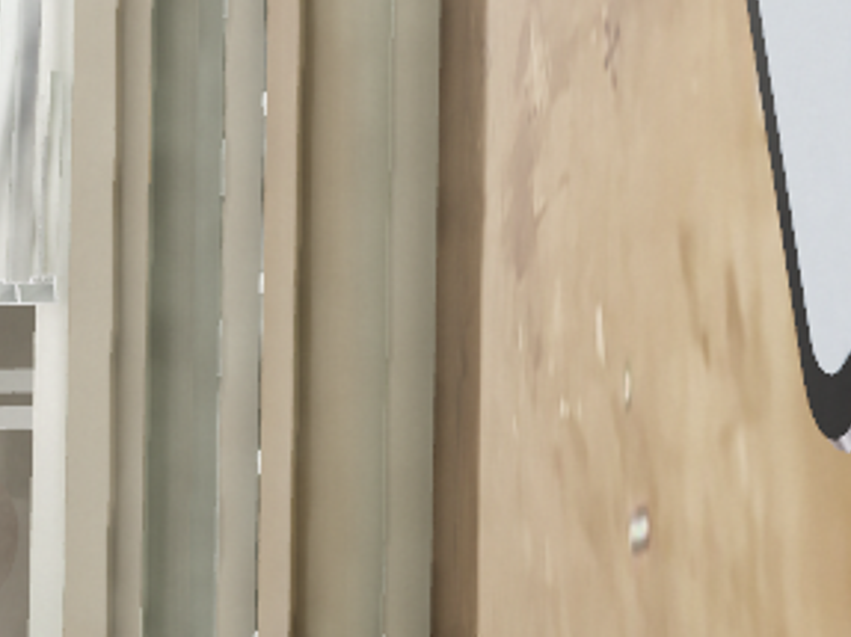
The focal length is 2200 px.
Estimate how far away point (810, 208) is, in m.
0.196
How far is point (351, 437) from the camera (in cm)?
49.8
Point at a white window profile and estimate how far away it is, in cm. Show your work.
Pixel: (158, 54)
Endpoints: (71, 102), (263, 105)
Apparent size = sqrt((263 - 71)^2 + (105 - 102)^2) = 192 px
Physical size ≈ 4.1 cm
Depth = focal length * physical size / apparent size = 2200 * 4.1 / 192 = 47.0 cm
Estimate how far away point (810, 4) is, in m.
0.197
